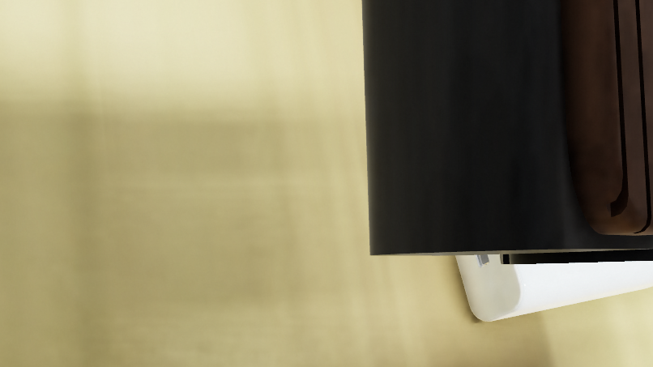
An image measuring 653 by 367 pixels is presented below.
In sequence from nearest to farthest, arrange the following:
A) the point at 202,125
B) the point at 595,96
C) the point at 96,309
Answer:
the point at 595,96 < the point at 96,309 < the point at 202,125

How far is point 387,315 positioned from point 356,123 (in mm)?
46

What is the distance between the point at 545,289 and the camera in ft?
0.597

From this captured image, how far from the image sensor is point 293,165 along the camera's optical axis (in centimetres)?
19.6

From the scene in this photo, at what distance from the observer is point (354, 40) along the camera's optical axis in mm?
214

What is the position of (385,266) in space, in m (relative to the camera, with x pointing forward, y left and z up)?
(0.196, -0.013, -0.019)

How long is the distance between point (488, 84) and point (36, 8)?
163 mm

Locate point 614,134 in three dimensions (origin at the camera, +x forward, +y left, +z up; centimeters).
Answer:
(4.6, -1.5, 0.3)

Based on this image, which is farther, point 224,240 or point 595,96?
point 224,240

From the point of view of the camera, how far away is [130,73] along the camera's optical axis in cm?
19.0

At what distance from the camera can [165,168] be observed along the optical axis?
186 millimetres

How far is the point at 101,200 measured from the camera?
17.9 cm

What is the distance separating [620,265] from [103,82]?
0.118m

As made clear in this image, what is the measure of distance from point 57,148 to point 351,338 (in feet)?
0.239

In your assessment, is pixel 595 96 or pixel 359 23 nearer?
pixel 595 96

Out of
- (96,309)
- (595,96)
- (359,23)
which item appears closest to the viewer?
(595,96)

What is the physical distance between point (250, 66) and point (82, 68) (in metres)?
0.038

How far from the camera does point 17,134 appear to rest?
0.177 metres

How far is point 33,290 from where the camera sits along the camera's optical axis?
6.63 inches

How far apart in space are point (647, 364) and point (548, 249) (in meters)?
0.184

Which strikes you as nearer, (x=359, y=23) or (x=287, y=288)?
(x=287, y=288)

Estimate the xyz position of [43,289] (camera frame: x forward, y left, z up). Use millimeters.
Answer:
(169, 55, -21)

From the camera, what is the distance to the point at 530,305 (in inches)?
7.21
